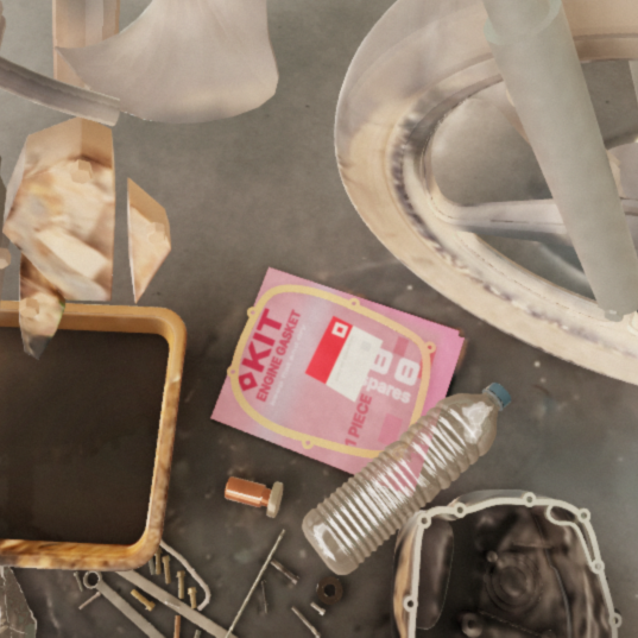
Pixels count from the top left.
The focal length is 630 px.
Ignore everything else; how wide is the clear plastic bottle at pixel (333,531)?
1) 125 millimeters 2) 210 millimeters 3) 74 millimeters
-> 3
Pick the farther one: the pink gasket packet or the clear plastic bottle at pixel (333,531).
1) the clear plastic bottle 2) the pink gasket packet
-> 2
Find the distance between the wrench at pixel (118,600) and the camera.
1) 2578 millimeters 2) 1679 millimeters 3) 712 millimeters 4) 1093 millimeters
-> 3
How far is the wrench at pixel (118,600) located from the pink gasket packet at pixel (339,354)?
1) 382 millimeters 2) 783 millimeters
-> 1
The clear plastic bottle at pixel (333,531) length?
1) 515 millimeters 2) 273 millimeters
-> 2
